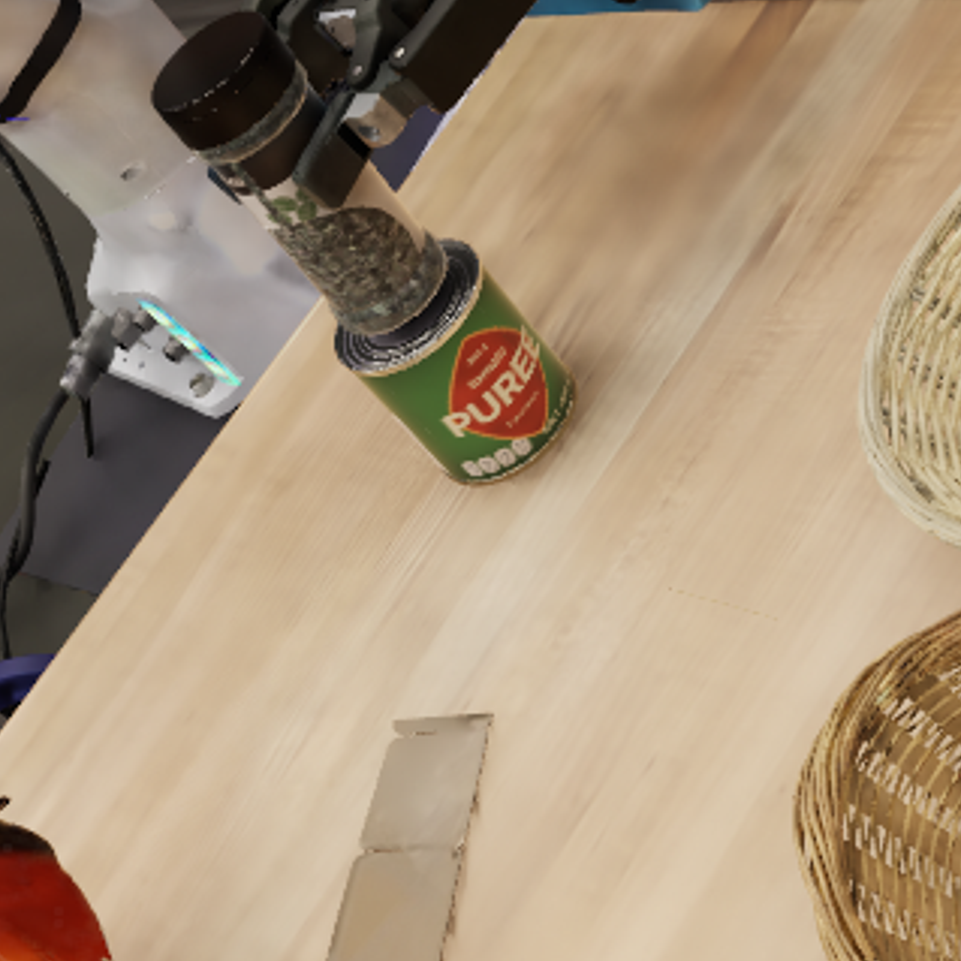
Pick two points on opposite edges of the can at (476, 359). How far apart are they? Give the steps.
Physical size ~ 6.4 cm
Opposite edges: (400, 424), (527, 317)
Apparent size = sqrt((527 - 400)**2 + (424 - 317)**2) = 166 px
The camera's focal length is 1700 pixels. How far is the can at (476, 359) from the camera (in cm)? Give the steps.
Distance = focal length * physical size / apparent size = 1700 * 6.4 / 166 = 65.5 cm
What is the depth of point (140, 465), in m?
1.057
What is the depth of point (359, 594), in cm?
69.0
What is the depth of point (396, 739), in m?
0.625
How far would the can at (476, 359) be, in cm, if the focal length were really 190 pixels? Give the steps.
Distance = focal length * physical size / apparent size = 190 * 6.4 / 166 = 7.3 cm
